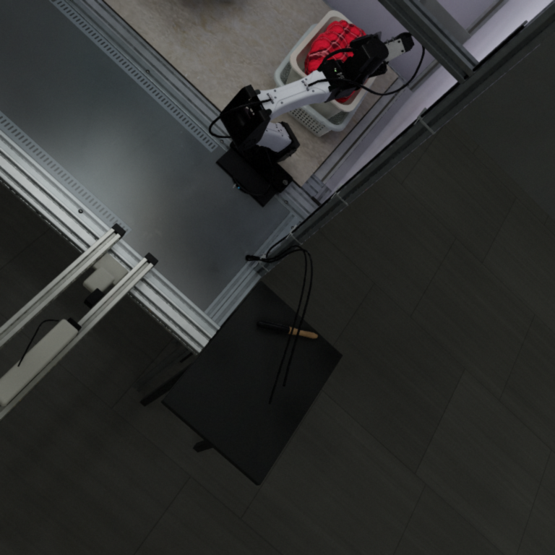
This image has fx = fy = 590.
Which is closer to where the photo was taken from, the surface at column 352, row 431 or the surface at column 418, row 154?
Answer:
surface at column 352, row 431
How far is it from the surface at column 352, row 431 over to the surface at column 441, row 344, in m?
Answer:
0.68
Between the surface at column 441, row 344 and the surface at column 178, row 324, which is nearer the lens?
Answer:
surface at column 178, row 324
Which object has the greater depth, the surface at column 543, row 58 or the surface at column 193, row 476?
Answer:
surface at column 543, row 58
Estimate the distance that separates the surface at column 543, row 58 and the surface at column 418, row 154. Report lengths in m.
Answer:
0.75
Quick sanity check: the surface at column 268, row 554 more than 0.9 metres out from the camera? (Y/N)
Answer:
Y
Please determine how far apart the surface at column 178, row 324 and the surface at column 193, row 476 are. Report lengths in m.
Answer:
0.87
